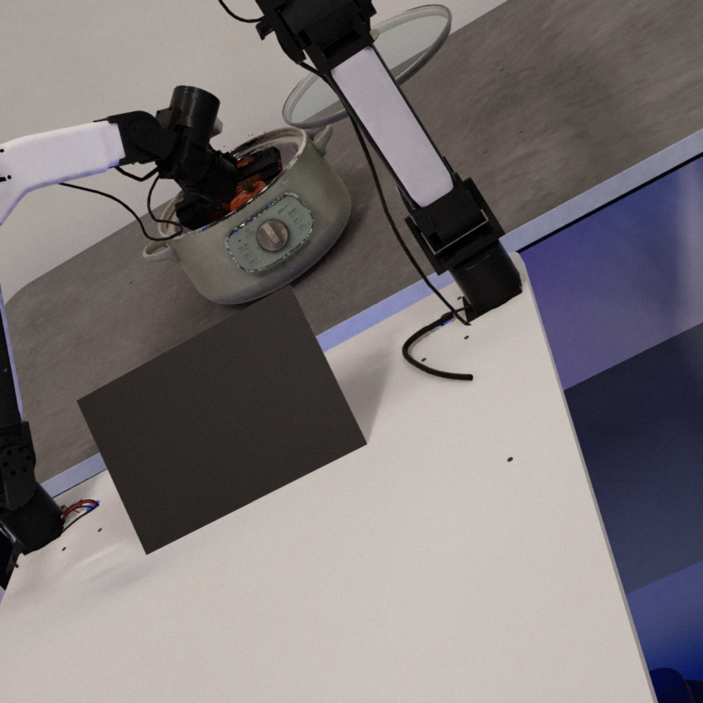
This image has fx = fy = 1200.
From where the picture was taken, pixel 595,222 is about 2.21 m away.
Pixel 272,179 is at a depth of 1.57 m.
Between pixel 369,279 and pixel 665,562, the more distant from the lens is pixel 665,562.
